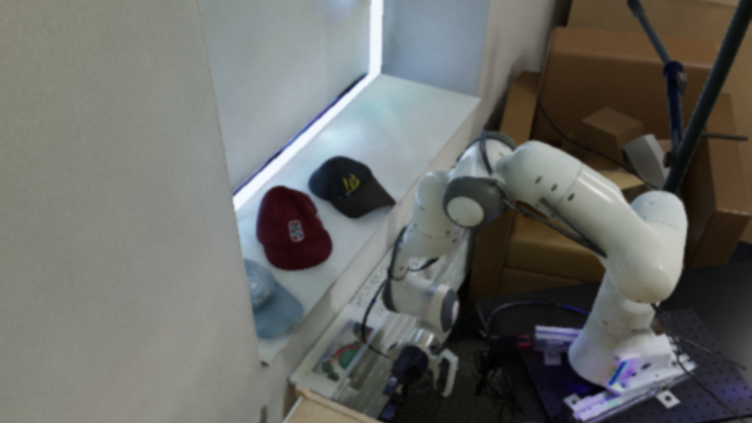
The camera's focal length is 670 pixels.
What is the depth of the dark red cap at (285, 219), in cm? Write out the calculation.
True span ≈ 23.8 cm
Endpoints: (270, 188), (308, 268)
Span in pixels = sqrt((308 - 270)^2 + (268 - 188)^2) = 89 px
Distance from the camera = focal length * true span / span in pixels = 670 * 23.8 / 89 = 179.2 cm
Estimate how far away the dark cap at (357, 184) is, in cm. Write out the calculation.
True span ≈ 15.2 cm
Endpoints: (334, 208), (371, 172)
Span in pixels = sqrt((371 - 334)^2 + (208 - 172)^2) = 52 px
Distance from the camera = focal length * true span / span in pixels = 670 * 15.2 / 52 = 195.8 cm
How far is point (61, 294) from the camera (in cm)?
91.9
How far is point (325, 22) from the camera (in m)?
1.997
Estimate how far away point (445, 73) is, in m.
2.297
